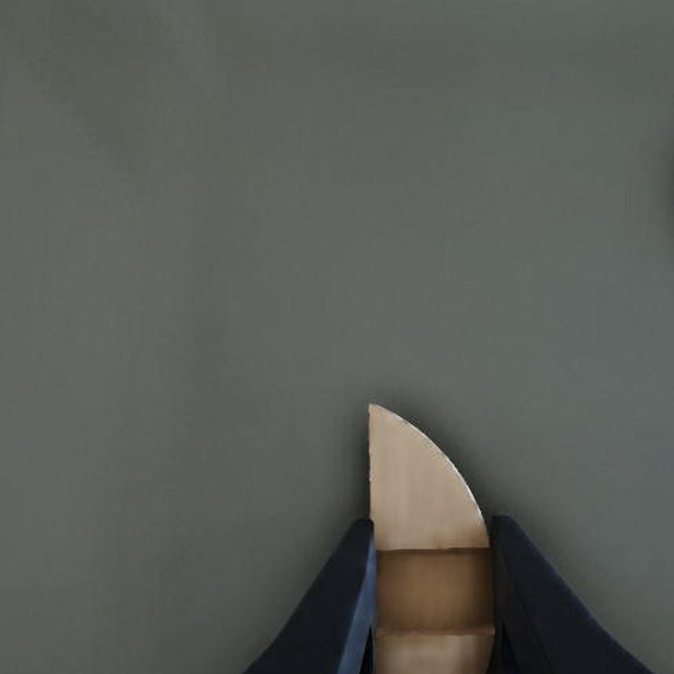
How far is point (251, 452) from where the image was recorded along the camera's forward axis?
0.118m

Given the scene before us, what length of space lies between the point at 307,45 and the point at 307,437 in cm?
7.5

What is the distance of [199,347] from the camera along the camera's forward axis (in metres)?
0.123

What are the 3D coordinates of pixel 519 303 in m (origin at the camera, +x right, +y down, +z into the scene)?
(0.032, -0.006, 0.118)

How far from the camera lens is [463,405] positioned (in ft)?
0.379

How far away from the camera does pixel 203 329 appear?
12.4 centimetres

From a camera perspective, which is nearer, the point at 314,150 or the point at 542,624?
the point at 542,624

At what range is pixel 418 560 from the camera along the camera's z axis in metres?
0.104

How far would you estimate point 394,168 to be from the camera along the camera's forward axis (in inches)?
4.97

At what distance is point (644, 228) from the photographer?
11.8 centimetres

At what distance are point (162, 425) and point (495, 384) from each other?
5.7cm

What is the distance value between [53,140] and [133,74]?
20mm

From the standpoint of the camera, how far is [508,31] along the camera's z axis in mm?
130

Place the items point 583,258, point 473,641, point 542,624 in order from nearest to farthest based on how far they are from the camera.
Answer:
point 542,624 < point 473,641 < point 583,258

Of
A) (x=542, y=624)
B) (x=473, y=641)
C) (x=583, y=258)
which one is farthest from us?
(x=583, y=258)

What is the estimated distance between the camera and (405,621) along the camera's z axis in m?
0.102

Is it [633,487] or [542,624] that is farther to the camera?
[633,487]

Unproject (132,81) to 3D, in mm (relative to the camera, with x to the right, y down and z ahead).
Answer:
(-39, -49, 136)

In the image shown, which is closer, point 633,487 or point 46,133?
point 633,487

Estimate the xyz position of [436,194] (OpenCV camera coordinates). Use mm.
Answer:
(18, -26, 124)

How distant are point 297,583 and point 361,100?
87 mm

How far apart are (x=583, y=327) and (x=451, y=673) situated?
5.9cm
